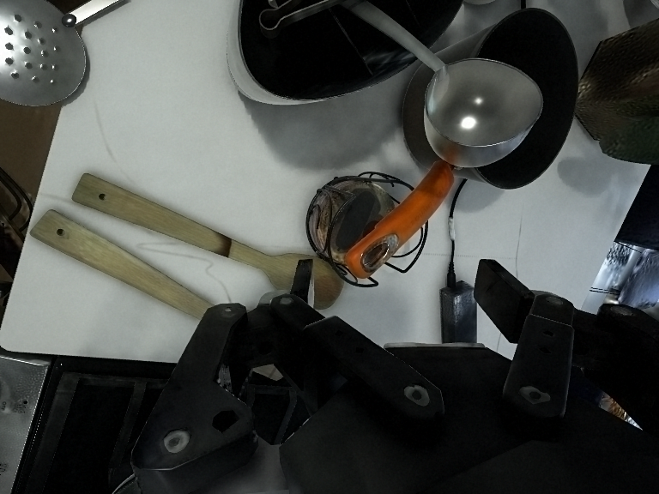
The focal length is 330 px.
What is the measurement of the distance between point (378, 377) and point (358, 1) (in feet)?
0.837

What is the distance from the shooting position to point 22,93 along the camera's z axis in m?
0.263

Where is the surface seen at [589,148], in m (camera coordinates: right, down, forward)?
(0.458, -0.173, 0.585)

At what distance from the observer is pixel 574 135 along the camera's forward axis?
22.01 inches

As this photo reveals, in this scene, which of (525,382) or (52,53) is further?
(52,53)

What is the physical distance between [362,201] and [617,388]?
28.9 centimetres

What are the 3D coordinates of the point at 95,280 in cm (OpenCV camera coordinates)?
(-22.6, 3.3, 32.1)

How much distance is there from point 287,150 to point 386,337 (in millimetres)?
310

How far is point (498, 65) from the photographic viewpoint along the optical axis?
0.206 m

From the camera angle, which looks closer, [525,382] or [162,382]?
[525,382]

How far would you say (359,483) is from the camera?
61 millimetres

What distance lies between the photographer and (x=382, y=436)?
7.0 cm

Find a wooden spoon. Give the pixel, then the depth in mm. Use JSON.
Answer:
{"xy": [187, 228], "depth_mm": 337}

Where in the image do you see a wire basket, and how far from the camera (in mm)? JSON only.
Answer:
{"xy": [374, 281], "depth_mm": 364}

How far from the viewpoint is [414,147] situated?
40.9 centimetres

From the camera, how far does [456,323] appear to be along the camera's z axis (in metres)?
0.512

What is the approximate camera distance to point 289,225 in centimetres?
38.9

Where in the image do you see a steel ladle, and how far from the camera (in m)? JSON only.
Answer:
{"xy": [470, 91], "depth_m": 0.227}

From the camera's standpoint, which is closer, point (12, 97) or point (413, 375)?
point (413, 375)

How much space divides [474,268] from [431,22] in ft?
1.286
